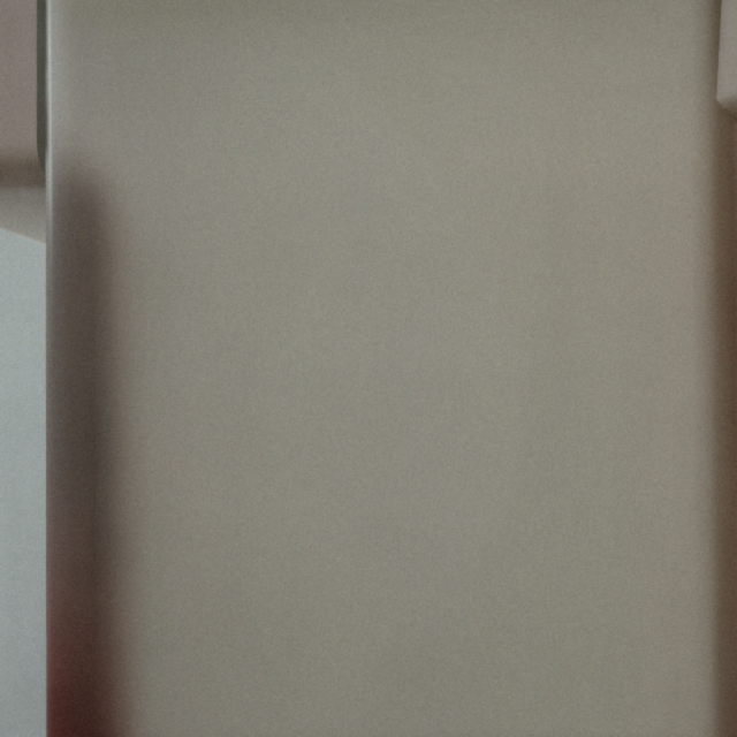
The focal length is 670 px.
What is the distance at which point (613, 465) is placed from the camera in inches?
1.54

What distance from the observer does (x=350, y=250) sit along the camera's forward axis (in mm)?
40

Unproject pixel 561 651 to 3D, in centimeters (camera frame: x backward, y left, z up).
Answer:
(-3.9, -1.1, -1.7)

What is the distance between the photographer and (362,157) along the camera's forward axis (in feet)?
0.13

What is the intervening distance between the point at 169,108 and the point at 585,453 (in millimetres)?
32

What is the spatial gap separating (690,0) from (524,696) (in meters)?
0.04

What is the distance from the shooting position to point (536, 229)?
39 millimetres

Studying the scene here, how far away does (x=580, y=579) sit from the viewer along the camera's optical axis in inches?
1.54

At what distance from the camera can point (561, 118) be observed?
1.55 inches

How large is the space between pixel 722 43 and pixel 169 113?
0.03 meters

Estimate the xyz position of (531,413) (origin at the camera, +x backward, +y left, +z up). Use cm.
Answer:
(-3.9, -1.0, -0.3)

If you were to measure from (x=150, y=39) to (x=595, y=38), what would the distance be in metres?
0.03

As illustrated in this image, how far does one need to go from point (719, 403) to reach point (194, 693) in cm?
3.6

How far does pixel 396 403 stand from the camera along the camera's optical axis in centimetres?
4.0

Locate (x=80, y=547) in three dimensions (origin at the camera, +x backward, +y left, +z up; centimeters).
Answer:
(-4.1, 1.8, -1.1)

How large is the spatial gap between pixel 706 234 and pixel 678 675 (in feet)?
0.08

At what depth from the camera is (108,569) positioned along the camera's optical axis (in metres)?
0.04

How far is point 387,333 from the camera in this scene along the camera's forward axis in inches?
1.57
